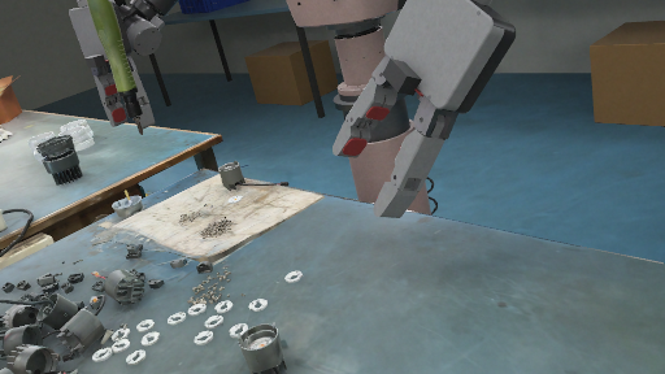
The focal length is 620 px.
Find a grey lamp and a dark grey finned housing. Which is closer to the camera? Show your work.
Grey lamp: pixel (263, 342), depth ≈ 69.6 cm
Dark grey finned housing: pixel (62, 170), depth ≈ 156.3 cm
Compare the depths: 69.6 < 156.3
Closer to the camera: grey lamp
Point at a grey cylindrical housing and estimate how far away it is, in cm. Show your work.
Location: (82, 324)
Edge pixels: (72, 316), (95, 340)
Apparent span = √((95 - 72)² + (340 - 316)²) = 33 px
Actual span ≈ 4.4 cm
Distance = focal length × actual span / apparent span = 620 × 4.4 / 33 = 82.7 cm
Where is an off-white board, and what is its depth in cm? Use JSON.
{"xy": [185, 242], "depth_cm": 105.7}
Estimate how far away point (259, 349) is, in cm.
66.3
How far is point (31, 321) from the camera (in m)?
0.897
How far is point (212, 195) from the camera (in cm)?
123.4
